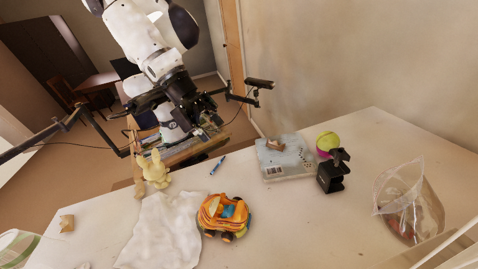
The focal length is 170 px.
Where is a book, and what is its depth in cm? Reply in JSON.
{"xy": [299, 162], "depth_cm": 50.2}
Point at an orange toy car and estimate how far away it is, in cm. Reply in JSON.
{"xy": [228, 212], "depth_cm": 37.5}
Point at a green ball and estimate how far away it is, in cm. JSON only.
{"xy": [325, 144], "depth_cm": 47.6}
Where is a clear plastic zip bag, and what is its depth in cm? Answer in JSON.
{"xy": [406, 224], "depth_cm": 31.8}
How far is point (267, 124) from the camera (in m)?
1.980
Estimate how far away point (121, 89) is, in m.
1.353
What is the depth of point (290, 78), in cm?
123.1
